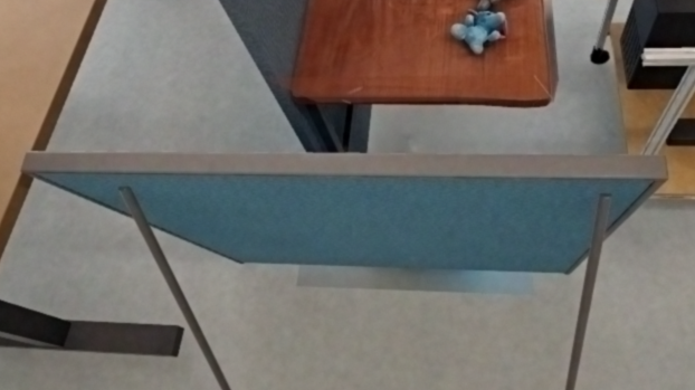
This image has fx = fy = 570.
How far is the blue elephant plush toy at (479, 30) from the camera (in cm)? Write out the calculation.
Physical size ≈ 6.2 cm
Opposite edges: (468, 44), (495, 13)
Apparent size = sqrt((495 - 468)^2 + (44 - 13)^2) = 41 px
Depth = focal length * physical size / apparent size = 570 * 6.2 / 41 = 86.2 cm
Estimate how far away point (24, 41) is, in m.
1.011
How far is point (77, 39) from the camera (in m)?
0.999
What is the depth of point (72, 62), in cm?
98.3
